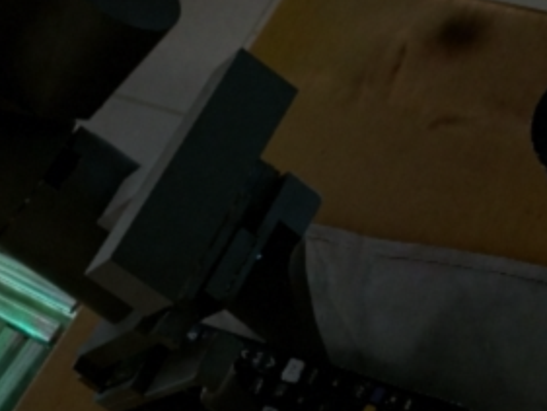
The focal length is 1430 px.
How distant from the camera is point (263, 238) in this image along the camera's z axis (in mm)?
525

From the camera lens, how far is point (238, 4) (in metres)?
2.141

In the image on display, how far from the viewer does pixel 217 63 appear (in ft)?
6.864

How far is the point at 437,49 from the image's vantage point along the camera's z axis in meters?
0.747

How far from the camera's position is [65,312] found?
892 millimetres

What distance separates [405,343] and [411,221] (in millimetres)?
74

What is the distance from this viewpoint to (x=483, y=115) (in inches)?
28.04

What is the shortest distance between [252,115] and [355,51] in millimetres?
296

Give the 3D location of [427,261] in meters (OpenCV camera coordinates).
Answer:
(0.072, 0.026, 0.667)

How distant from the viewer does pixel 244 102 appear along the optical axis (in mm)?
482

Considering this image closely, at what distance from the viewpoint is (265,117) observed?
48.4cm

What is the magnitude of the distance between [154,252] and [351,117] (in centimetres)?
30.6

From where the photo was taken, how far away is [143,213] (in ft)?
1.498

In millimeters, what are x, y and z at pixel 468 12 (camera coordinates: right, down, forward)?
(103, -102, 753)

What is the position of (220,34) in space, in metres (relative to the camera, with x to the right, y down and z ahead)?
(-0.078, -0.254, 2.122)
